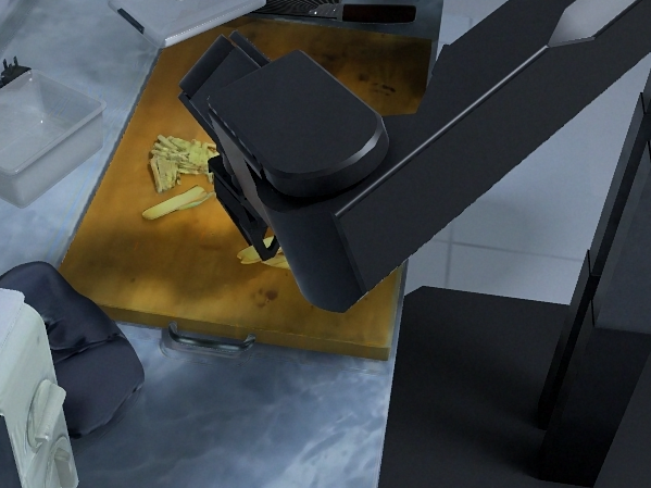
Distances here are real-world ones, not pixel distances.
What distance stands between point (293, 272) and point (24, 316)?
0.195m

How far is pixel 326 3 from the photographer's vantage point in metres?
1.478

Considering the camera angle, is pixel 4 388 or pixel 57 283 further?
pixel 57 283

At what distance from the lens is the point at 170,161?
3.896ft

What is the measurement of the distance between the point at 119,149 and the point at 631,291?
2.116ft

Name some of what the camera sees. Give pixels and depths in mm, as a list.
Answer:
- translucent lid (198, 3): 1308 mm
- clear plastic container (10, 136): 1232 mm

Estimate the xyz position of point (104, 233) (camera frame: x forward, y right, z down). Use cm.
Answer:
(110.4, -24.0, -1.2)

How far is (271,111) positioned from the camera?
2.250ft

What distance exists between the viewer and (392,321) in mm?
1033

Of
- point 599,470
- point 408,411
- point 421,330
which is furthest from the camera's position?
point 421,330

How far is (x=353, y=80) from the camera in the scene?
132.9cm

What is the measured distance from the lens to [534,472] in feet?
5.107

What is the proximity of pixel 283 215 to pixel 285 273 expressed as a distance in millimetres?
448

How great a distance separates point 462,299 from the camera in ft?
5.928

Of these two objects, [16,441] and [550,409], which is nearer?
[16,441]

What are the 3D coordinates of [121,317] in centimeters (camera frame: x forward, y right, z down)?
(103.9, -20.9, 7.6)

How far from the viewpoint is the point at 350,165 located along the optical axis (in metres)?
0.612

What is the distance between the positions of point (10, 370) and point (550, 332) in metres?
1.238
